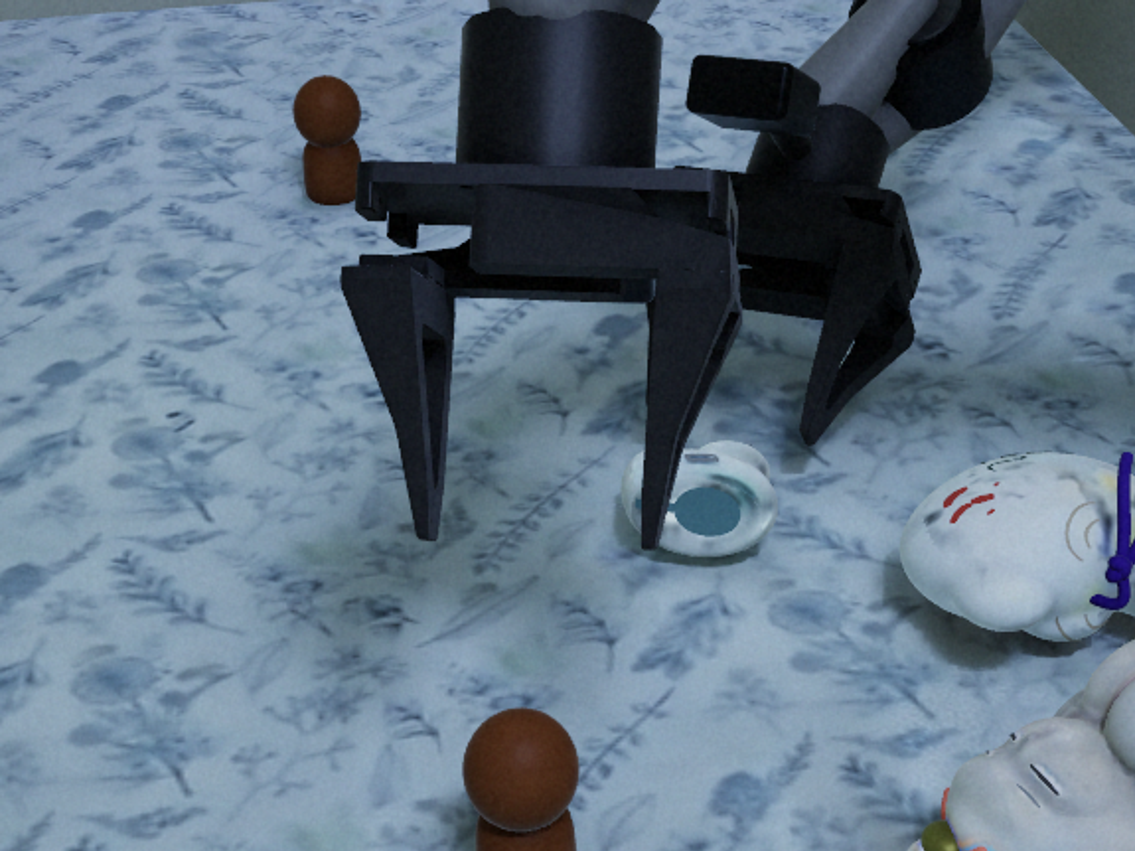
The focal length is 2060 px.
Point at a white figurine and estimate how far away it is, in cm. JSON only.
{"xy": [1078, 563], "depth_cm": 72.0}
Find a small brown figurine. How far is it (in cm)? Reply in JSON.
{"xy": [529, 755], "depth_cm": 61.3}
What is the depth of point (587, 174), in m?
0.553
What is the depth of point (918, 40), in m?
0.876
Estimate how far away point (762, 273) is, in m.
0.893
